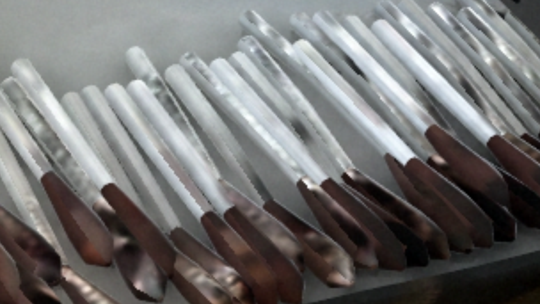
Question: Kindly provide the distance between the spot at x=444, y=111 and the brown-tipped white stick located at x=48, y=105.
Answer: Looks like 71 millimeters.

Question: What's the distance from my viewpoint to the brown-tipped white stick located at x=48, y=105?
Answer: I'd say 400 millimeters.

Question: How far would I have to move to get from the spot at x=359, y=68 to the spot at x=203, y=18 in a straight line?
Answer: I'd say 33 millimeters.

